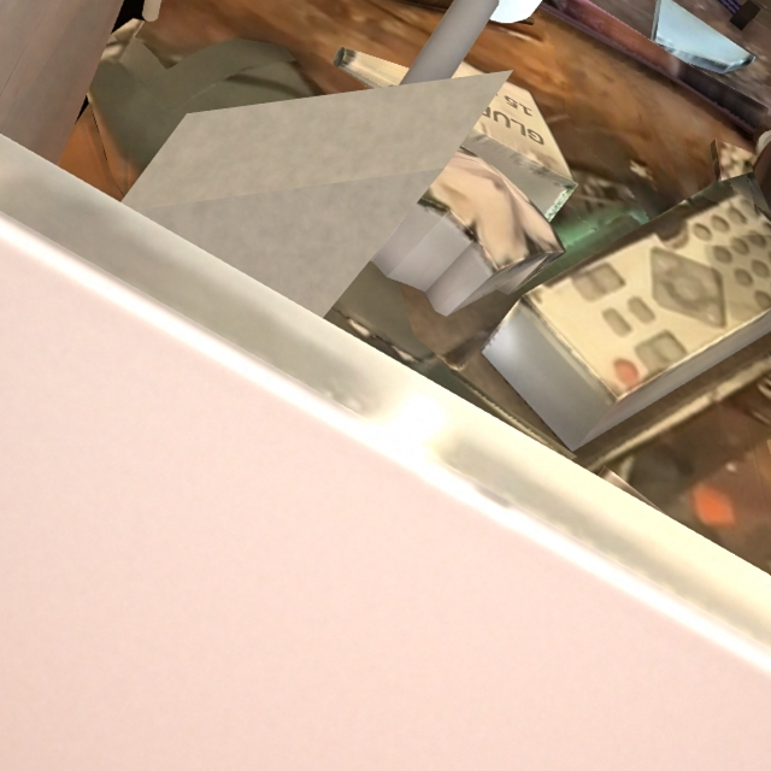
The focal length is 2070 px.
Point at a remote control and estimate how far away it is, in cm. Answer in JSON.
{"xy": [617, 321], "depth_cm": 57.6}
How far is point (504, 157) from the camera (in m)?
0.610
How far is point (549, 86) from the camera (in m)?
0.682
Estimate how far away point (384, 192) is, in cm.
39.3
